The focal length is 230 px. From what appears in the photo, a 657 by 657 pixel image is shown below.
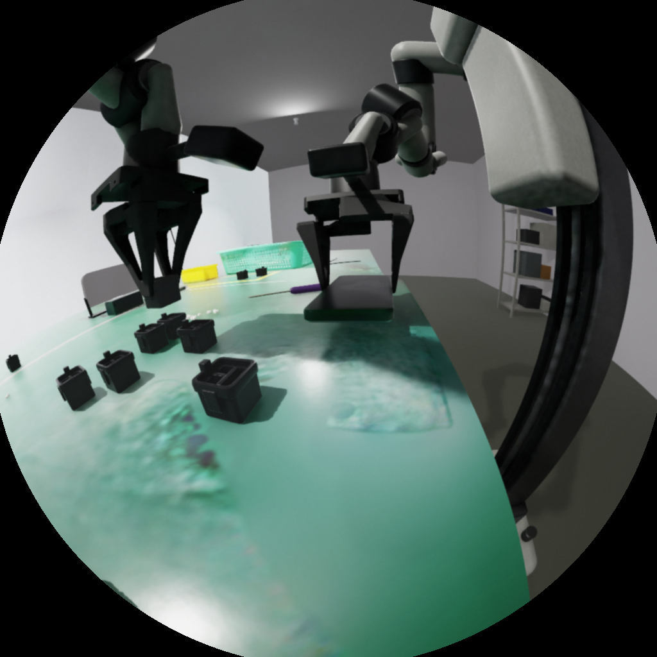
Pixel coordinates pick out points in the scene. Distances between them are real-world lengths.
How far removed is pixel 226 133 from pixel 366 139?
0.161 meters

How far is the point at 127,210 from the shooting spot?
0.108 m

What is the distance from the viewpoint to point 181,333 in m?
0.183

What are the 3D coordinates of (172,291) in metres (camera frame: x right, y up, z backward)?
(-0.137, 0.033, -0.173)

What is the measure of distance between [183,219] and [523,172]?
0.348 metres

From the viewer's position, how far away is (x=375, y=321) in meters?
0.165

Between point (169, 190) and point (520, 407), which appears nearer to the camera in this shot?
point (169, 190)

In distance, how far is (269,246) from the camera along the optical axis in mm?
762

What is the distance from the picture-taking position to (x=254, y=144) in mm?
117

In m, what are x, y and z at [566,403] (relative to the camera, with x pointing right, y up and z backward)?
(0.360, -0.114, -0.208)

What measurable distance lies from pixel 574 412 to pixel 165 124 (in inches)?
24.50

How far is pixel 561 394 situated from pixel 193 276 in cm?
103.7

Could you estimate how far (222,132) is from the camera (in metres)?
0.095

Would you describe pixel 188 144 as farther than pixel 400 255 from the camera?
No

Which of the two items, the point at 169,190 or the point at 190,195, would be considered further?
the point at 190,195

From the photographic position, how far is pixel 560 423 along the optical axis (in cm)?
22.0

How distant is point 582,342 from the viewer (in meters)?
0.183
